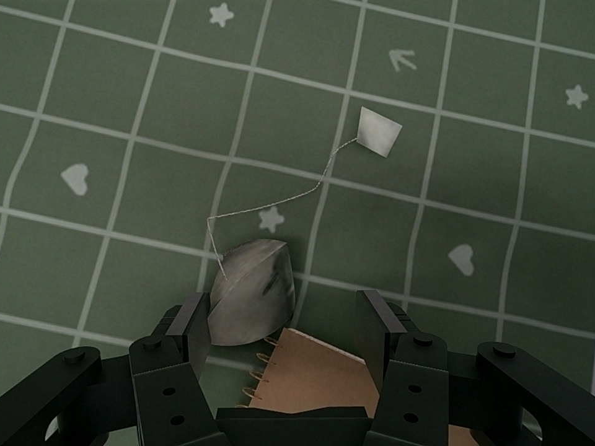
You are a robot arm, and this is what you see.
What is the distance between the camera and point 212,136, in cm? 18.6 centimetres.
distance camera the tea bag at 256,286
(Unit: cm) 15.3 centimetres.
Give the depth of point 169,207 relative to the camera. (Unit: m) 0.180 metres.
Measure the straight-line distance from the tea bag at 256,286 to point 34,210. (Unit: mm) 112 millimetres.
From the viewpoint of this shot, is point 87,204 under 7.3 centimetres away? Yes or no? No.
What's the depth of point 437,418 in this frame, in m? 0.070 metres.
